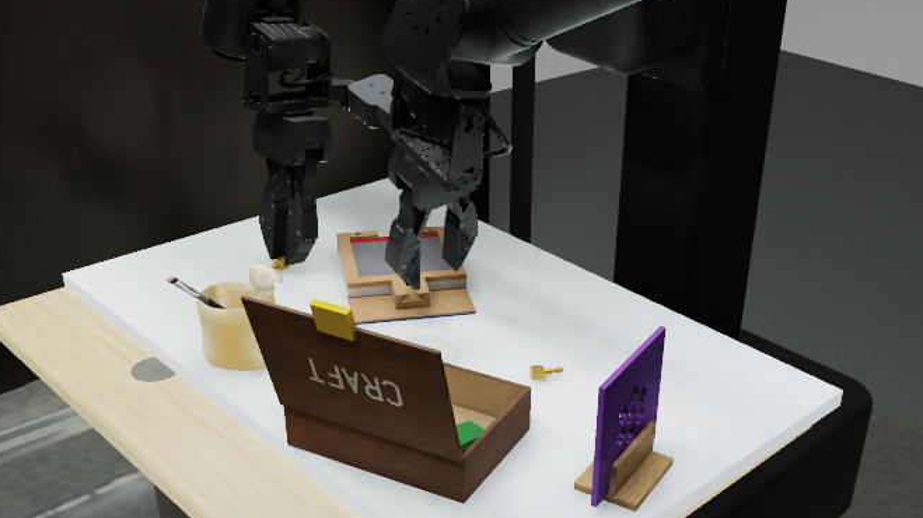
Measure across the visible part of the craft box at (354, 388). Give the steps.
Real span: about 25.0 cm
Opposite edges: (263, 358), (518, 443)
Span in pixels = sqrt((518 - 263)^2 + (443 - 358)^2) = 269 px
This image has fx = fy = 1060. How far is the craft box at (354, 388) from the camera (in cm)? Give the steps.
Depth = focal length * real span / span in pixels = 1060 * 25.0 / 269 = 98.5 cm
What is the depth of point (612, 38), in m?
1.293
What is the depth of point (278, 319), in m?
0.902
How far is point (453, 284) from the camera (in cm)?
130.6
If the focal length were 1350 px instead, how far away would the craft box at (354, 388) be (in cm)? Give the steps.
Depth = focal length * real span / span in pixels = 1350 * 25.0 / 269 = 125.5 cm
